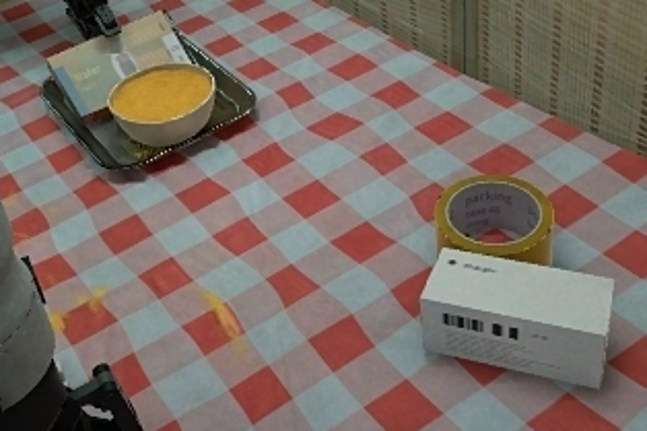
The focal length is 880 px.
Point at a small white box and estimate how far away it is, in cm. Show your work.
Pixel: (466, 308)
Edges: (420, 297), (607, 334)
Span in the image = √((607 − 420)² + (334 − 297)²) = 191 px
True span ≈ 14.0 cm
Distance = focal length × true span ÷ span in the image = 880 × 14.0 ÷ 191 = 64.5 cm
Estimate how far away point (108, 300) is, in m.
0.812
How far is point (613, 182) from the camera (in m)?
0.866
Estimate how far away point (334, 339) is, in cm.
74.6
